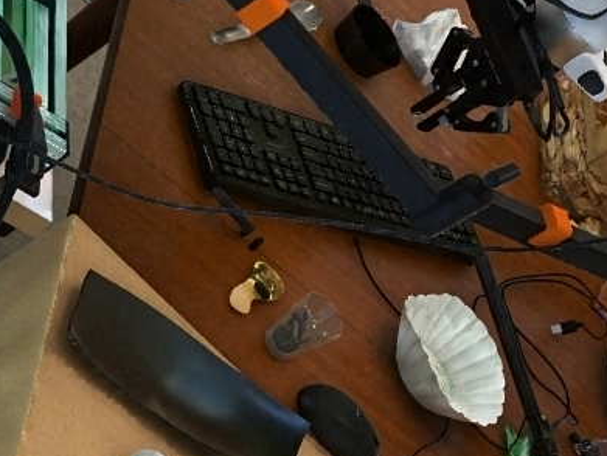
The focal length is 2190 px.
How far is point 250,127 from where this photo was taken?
89.52 inches

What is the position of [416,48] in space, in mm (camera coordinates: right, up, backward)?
(135, 214, -2628)

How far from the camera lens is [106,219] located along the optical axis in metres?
2.038

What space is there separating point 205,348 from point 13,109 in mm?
300

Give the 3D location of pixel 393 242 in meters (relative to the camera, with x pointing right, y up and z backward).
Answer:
(0.098, -0.016, -2.393)

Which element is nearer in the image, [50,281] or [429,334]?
[50,281]

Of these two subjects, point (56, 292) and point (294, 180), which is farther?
point (294, 180)

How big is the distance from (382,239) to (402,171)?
93.2 centimetres

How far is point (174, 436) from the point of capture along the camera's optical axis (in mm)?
1951

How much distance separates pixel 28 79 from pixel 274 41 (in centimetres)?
45.7

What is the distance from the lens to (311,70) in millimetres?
1428

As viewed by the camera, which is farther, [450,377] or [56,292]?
[450,377]

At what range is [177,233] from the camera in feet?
6.933

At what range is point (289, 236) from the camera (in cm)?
225.9

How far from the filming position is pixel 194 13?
233.8cm

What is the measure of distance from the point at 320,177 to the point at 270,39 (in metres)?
0.898

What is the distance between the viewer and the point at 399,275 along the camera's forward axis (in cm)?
238.6
